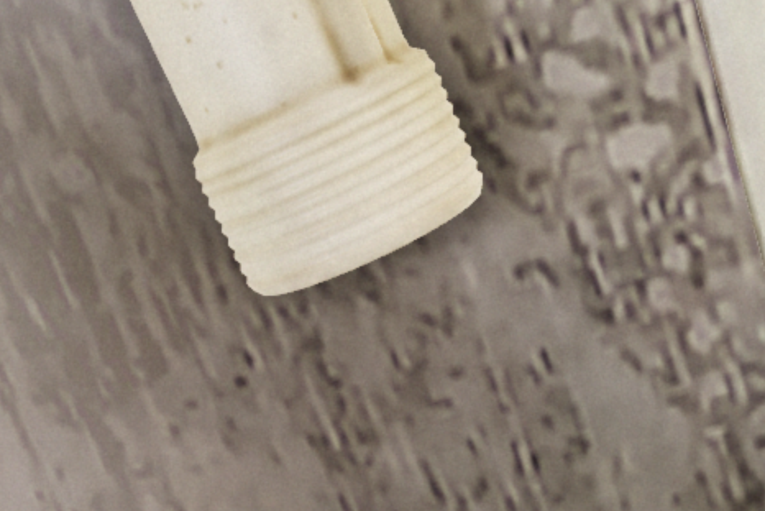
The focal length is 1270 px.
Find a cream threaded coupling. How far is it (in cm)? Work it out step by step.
Pixel: (371, 145)
Opposite edges: (185, 115), (397, 24)
Size in the image = sqrt((397 - 185)**2 + (115 - 24)**2) = 231 px
True size ~ 2.6 cm
Depth = focal length * true size / size in the image = 1270 * 2.6 / 231 = 14.3 cm
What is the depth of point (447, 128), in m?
0.141
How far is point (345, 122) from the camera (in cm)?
13.5
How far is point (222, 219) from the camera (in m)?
0.146
